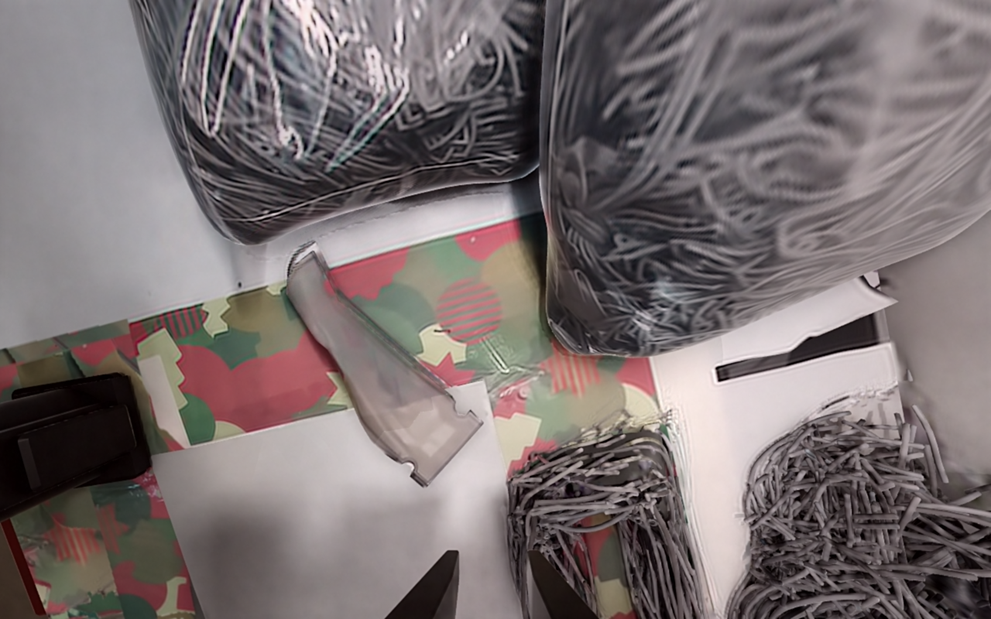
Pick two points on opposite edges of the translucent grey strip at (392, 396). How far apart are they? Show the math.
True size ≈ 13.9 cm
Edge pixels: (286, 289), (453, 457)
Apparent size = √((453 − 286)² + (457 − 289)²) = 237 px
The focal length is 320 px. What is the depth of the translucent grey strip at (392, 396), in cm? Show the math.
Distance = focal length × true size / apparent size = 320 × 13.9 / 237 = 18.8 cm
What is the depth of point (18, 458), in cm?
14.4
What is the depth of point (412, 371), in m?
0.18
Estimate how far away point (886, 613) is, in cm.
14.5
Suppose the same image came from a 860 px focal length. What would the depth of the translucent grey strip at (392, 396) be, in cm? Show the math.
Distance = focal length × true size / apparent size = 860 × 13.9 / 237 = 50.4 cm
